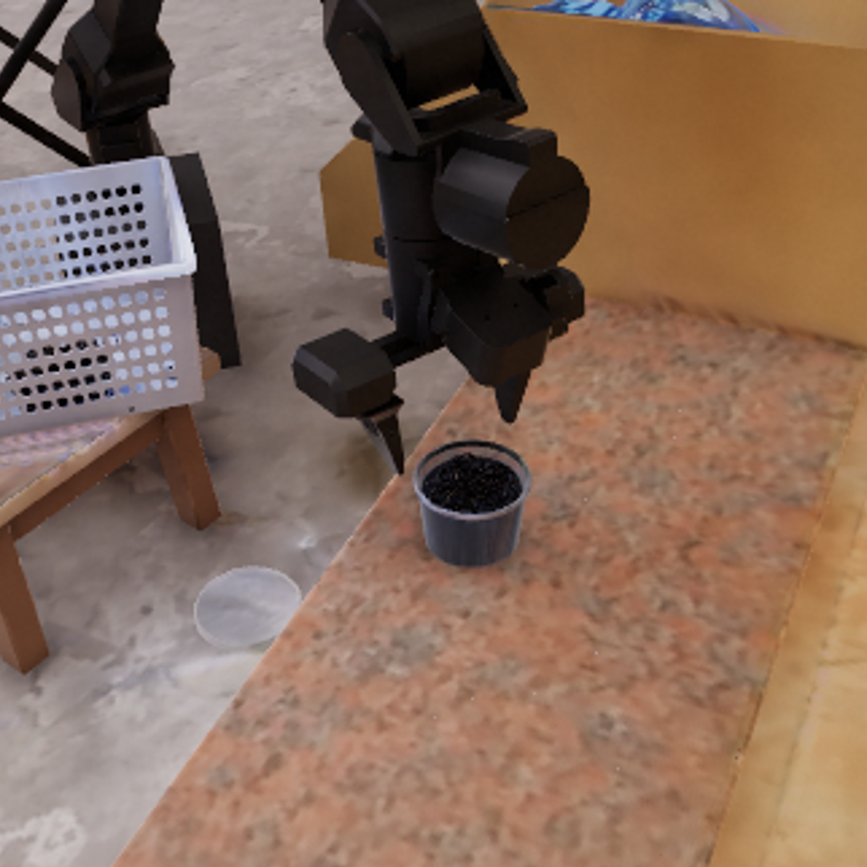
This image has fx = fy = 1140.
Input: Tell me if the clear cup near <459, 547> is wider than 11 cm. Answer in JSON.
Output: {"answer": false}
